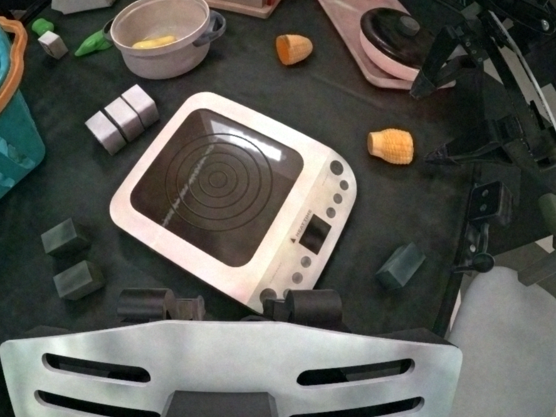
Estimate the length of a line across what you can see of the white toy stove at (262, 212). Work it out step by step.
Real span ≈ 18.1 cm
Edges: (150, 145), (330, 253)
Span in the image = √((330 - 150)² + (253 - 145)²) = 210 px
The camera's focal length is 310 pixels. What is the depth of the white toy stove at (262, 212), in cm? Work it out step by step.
Depth = focal length · real span / span in the image = 310 · 18.1 / 210 = 26.7 cm
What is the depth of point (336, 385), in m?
0.075
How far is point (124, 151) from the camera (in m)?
0.304
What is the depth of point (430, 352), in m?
0.074
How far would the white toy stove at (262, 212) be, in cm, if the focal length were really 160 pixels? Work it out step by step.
Depth = focal length · real span / span in the image = 160 · 18.1 / 210 = 13.8 cm
